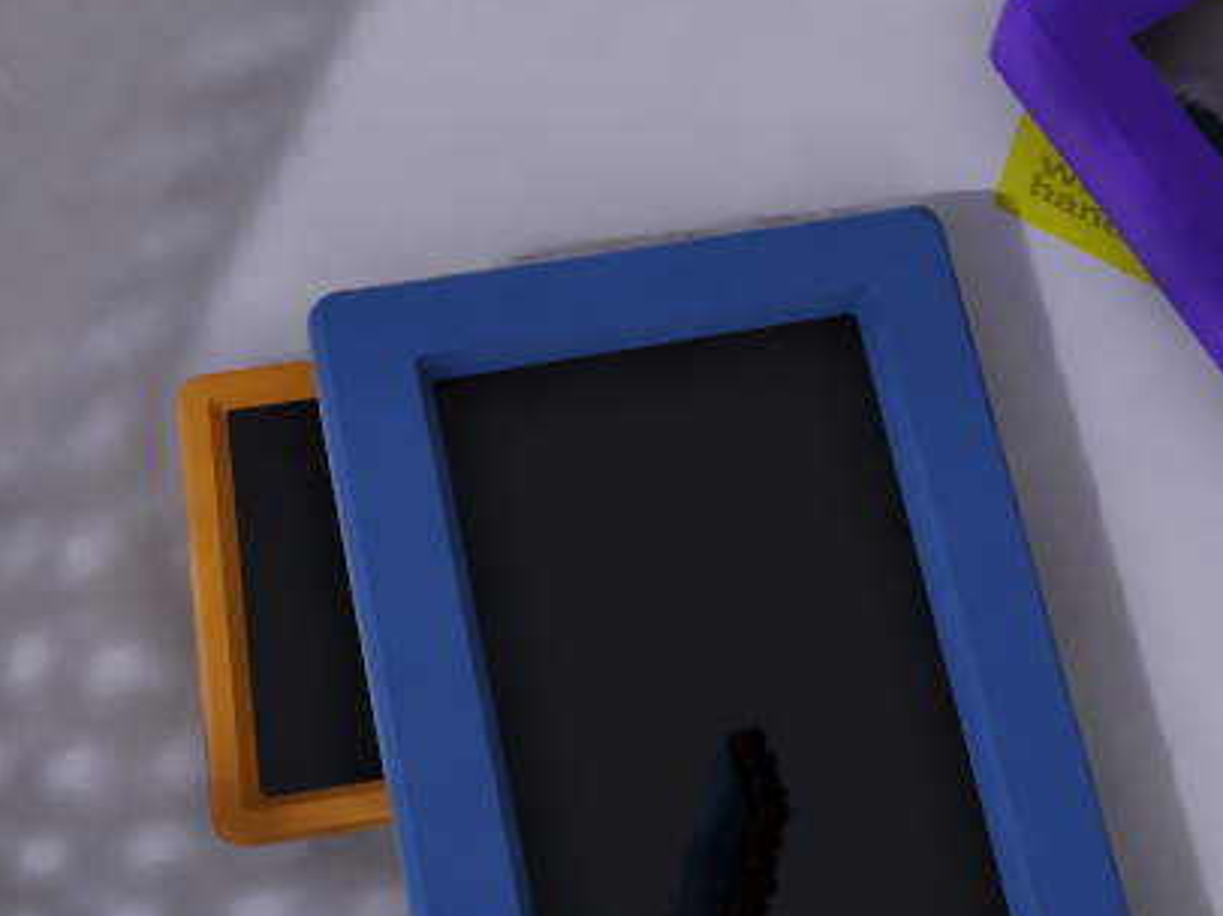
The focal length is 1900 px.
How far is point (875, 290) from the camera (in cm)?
20.7
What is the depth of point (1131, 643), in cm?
21.3
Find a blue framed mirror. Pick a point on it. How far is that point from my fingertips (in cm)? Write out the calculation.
Where the fingertips would meet: pixel (679, 88), depth ≈ 10.5 cm
Blue framed mirror: pixel (613, 525), depth ≈ 20.0 cm
Ahead = object depth - fingertip depth = 20.0 - 10.5 = 9.5 cm
Right of the fingertips ≈ -0.9 cm
Down from the fingertips ≈ 2.8 cm
Straight-line distance = √(ahead² + right² + down²) = √(9.5² + (-0.9)² + 2.8²) = 9.9 cm
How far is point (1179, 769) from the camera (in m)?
0.21
